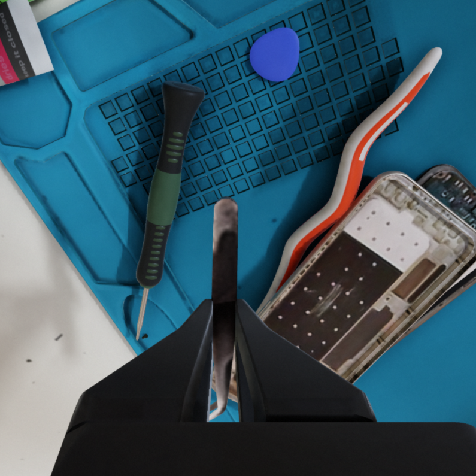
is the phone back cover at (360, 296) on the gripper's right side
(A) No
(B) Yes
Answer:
B
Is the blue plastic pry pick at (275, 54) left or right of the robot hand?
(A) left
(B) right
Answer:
B
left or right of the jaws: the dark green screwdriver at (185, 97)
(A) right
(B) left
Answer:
B
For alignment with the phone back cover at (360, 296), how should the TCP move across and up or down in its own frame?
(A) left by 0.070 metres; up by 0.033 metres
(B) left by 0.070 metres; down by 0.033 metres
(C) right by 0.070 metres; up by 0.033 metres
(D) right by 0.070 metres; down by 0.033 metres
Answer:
D
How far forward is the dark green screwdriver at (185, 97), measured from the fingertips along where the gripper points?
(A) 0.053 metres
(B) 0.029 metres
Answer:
A
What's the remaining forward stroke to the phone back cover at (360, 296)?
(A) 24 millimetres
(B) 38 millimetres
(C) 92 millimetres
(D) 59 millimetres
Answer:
D
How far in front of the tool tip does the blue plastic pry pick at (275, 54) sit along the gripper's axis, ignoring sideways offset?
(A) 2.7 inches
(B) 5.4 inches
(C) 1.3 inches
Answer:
A
